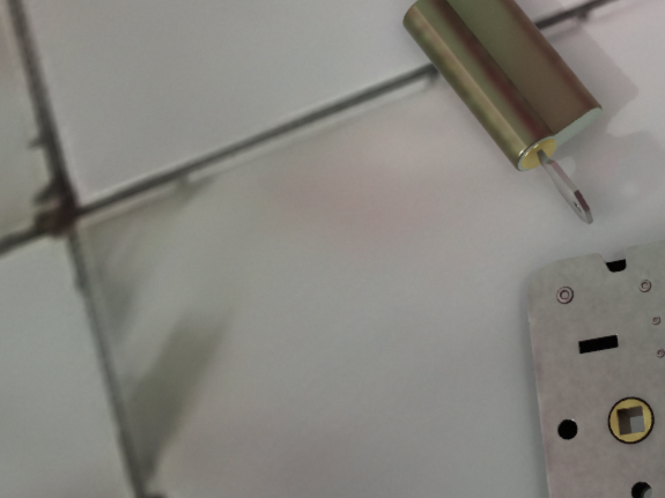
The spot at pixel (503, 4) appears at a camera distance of seventy-seven centimetres.
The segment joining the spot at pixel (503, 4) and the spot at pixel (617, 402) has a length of thirteen centimetres.
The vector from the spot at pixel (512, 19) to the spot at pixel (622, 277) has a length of nine centimetres.
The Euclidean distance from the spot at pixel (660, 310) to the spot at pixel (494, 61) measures ten centimetres.
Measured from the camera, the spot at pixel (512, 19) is seventy-seven centimetres away.
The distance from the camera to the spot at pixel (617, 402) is seventy-two centimetres.
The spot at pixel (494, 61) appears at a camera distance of seventy-six centimetres.
